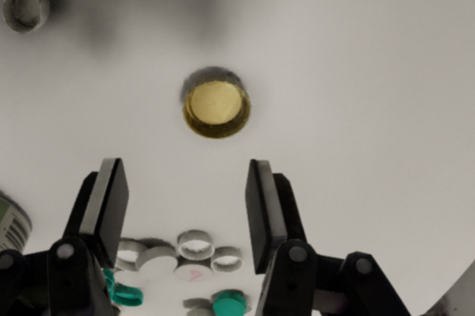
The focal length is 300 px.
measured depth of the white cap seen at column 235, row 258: 282 millimetres
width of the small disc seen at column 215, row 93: 40 millimetres
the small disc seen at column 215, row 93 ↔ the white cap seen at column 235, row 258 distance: 181 millimetres
